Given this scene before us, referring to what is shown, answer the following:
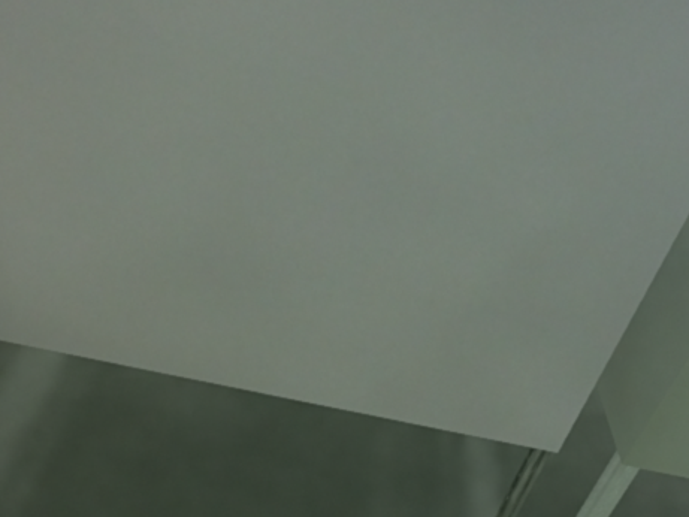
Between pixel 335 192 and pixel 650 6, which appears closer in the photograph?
pixel 650 6

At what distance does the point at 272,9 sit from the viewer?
1035mm

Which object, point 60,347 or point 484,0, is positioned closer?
point 484,0

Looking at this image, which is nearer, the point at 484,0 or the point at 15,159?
the point at 484,0

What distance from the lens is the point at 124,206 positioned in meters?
1.232

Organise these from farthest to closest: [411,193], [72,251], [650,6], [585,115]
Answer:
1. [72,251]
2. [411,193]
3. [585,115]
4. [650,6]

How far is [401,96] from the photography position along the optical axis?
109.4 cm

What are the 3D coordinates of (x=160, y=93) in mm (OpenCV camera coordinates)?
(-283, -254, 1115)

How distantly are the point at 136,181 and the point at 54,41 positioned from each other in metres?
0.250

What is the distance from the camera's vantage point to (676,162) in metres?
1.124

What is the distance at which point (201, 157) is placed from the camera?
1.171 m

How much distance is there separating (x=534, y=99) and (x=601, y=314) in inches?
16.69

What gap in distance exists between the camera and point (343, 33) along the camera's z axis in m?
1.048

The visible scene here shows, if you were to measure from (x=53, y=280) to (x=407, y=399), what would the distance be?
70.9 cm

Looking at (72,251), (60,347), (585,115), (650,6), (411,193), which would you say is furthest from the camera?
(60,347)

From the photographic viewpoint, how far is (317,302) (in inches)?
51.80

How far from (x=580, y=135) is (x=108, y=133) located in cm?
73.5

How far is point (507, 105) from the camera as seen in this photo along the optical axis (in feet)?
3.581

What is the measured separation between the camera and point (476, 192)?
46.18 inches

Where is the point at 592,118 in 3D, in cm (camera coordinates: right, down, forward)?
(36.6, -20.7, 109.5)

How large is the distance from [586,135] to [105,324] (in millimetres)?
918

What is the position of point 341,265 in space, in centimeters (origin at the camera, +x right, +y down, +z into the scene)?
(-0.5, 1.2, 126.7)

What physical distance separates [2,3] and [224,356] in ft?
2.349
